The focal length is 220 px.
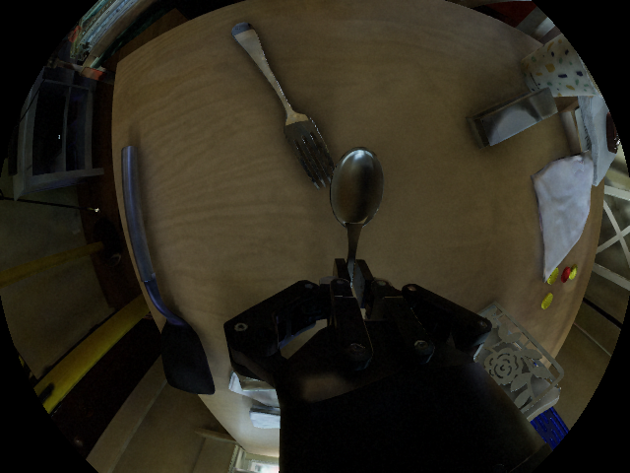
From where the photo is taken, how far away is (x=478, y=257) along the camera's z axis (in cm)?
21.1

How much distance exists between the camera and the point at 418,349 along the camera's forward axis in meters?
0.07

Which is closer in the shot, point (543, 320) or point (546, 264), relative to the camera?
point (546, 264)

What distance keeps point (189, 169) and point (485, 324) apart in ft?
0.89

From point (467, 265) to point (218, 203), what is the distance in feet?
0.93

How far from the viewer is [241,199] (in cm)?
20.4

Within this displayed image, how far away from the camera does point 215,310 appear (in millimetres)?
242

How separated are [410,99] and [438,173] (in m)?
0.08

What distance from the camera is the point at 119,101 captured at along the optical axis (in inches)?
6.73

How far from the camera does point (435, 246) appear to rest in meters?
0.21

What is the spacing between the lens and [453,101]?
0.549 feet

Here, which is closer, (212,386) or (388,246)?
(388,246)

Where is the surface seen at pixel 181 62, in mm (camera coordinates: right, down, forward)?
(-151, -197, 162)

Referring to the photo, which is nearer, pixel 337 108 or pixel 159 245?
pixel 337 108

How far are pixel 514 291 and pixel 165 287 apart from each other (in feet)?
1.60

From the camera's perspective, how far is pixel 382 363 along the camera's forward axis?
0.224ft

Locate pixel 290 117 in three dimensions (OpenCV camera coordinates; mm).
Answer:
(-21, -102, 170)
